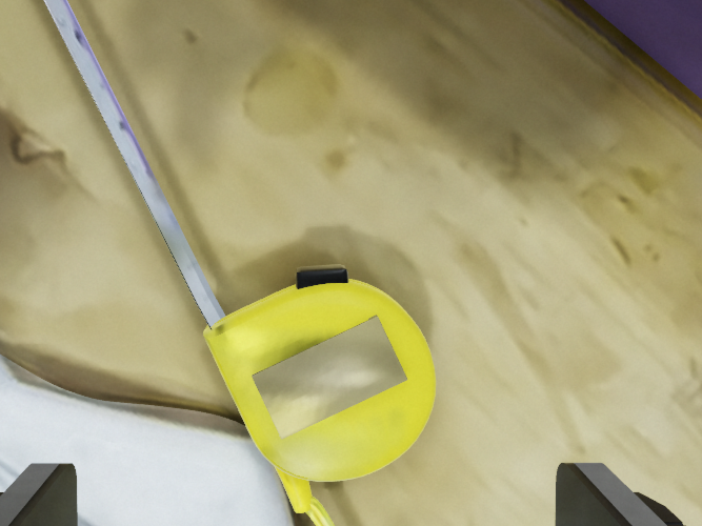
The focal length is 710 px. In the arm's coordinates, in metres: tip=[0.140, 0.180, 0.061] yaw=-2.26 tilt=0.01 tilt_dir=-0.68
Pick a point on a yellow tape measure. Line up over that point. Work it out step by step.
Yellow tape measure: pixel (305, 369)
Spot straight below the gripper: (310, 386)
Gap right in the picture ~ -0.002 m
Gap up in the picture ~ 0.005 m
Picture right, in the arm's axes = (cos(yaw), sin(yaw)) = (cos(-2.26), sin(-2.26)) = (-0.636, -0.772)
Picture up, in the arm's axes = (-sin(yaw), cos(yaw)) = (0.772, -0.636)
Move = gap right * picture right + gap up * picture up = -0.002 * (-0.636, -0.772) + 0.005 * (0.772, -0.636) = (0.005, -0.002) m
Goal = tip + move = (0.140, 0.180) + (0.005, -0.002) = (0.145, 0.178) m
Distance to move = sqrt(0.005**2 + (-0.002)**2) = 0.005 m
Lined up already (within 0.02 m)? 0.005 < 0.02, so yes
